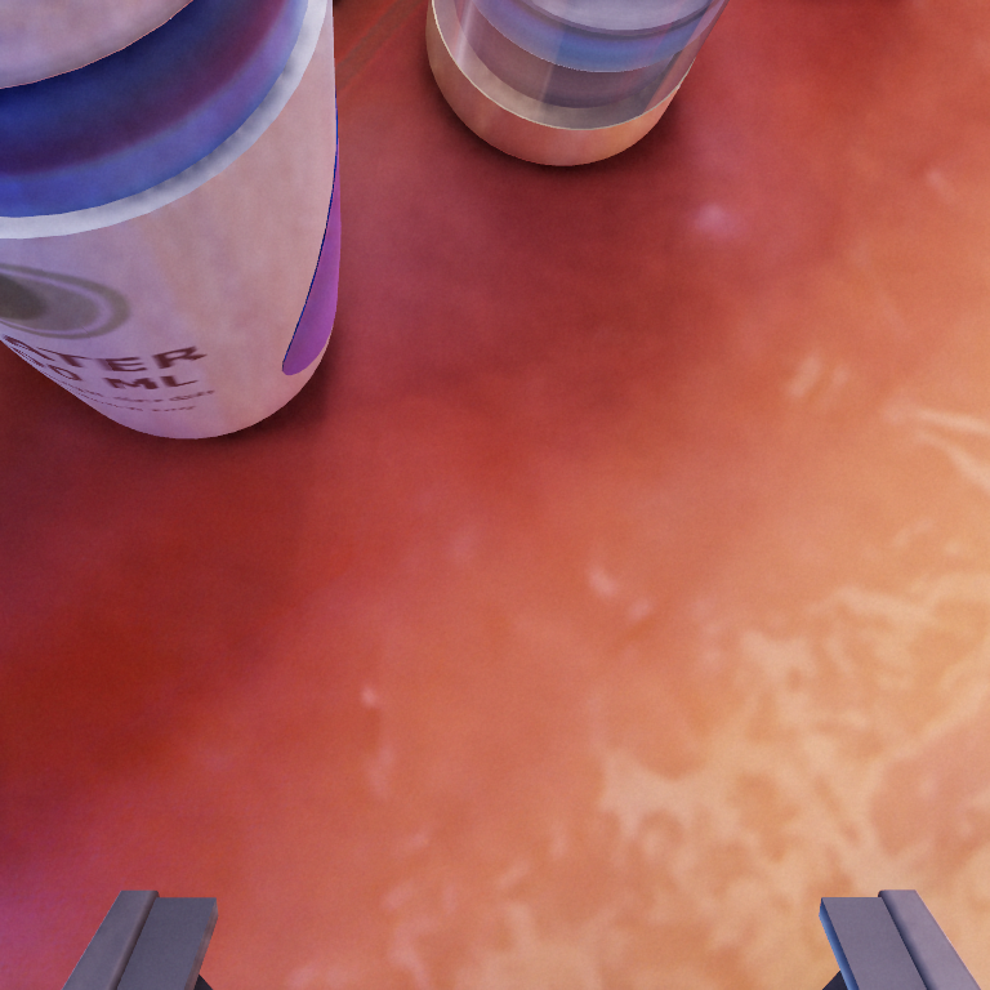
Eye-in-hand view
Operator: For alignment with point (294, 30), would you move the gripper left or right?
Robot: Point (294, 30)? left.
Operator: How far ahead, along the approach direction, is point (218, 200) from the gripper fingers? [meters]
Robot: Roughly 0.012m.
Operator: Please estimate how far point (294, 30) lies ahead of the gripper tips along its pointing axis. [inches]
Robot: Roughly 0.5in ahead of the tips.
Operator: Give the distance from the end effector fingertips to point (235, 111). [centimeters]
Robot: Roughly 10.7cm.
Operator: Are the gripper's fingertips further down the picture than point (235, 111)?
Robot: Yes.
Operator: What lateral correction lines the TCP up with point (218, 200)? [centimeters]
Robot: It comes to 3.6cm left.
